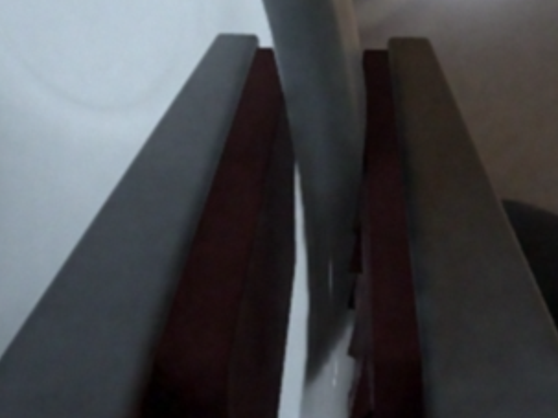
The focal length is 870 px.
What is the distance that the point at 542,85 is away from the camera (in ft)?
0.451

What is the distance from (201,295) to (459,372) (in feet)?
0.041

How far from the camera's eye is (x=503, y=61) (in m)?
0.139

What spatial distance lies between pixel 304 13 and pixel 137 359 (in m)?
0.022

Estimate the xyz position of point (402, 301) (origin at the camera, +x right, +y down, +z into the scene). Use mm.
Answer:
(6, 4, 39)

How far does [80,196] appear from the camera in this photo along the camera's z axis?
0.141 metres

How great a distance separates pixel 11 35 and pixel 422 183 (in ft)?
0.354

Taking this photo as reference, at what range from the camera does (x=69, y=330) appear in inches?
1.42

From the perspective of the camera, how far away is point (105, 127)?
5.38 inches

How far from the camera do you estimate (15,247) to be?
143mm

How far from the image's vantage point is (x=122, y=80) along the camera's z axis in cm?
13.1

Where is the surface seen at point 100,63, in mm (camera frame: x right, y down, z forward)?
(-27, -22, 132)

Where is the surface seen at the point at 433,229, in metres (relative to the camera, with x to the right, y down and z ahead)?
(0.008, 0.001, 0.043)

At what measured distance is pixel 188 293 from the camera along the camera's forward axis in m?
0.040

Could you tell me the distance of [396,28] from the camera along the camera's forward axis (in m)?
0.147
